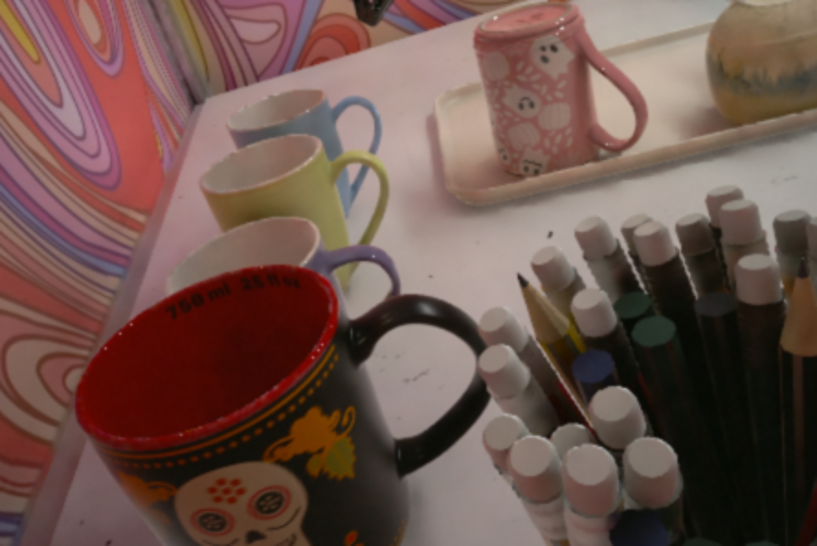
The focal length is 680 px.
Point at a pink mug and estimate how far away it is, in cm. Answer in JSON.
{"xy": [549, 45], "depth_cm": 49.3}
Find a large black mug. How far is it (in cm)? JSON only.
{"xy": [265, 398], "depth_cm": 22.2}
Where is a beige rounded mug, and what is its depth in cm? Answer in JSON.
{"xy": [786, 50], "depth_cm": 48.7}
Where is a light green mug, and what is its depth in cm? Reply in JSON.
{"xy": [248, 177], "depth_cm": 48.0}
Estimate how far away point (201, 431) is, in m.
0.216
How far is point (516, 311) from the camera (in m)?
0.414
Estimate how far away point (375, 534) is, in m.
0.274
